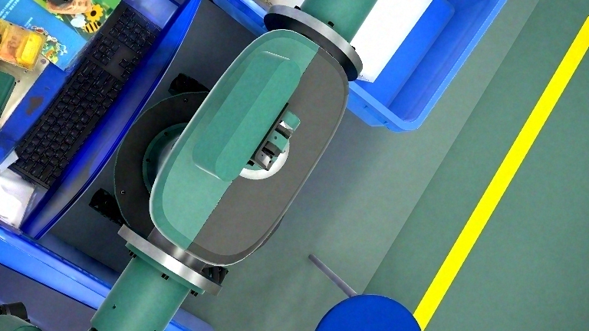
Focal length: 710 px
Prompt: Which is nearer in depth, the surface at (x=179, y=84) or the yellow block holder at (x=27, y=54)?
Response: The yellow block holder at (x=27, y=54).

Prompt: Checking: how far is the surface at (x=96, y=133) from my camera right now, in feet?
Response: 5.0 feet.

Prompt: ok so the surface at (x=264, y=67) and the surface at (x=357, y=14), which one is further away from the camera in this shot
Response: The surface at (x=357, y=14).

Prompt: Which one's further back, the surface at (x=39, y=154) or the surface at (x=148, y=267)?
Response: The surface at (x=39, y=154).

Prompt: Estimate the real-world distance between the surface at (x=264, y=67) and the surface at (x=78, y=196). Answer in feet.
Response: 2.8 feet.

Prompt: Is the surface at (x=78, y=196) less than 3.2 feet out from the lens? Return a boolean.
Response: False

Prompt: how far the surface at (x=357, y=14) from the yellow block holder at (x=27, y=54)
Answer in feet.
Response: 2.3 feet.

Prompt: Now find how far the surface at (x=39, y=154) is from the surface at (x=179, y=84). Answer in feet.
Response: 2.1 feet.

